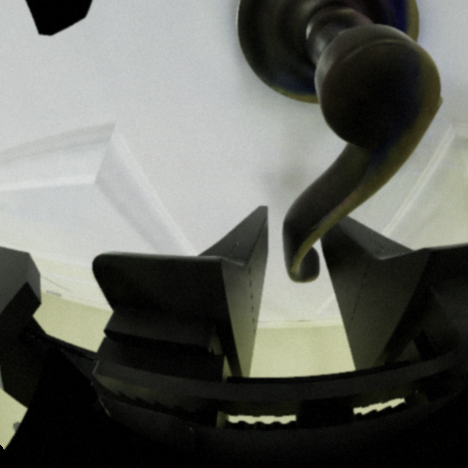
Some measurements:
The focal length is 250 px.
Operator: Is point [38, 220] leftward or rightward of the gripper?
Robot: left
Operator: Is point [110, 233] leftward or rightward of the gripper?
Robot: left
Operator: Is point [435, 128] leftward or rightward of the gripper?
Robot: right
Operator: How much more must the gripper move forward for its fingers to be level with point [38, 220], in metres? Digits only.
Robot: 0.068
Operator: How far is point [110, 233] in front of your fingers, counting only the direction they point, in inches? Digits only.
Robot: 3.0
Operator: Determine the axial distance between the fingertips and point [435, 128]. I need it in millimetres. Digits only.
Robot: 12
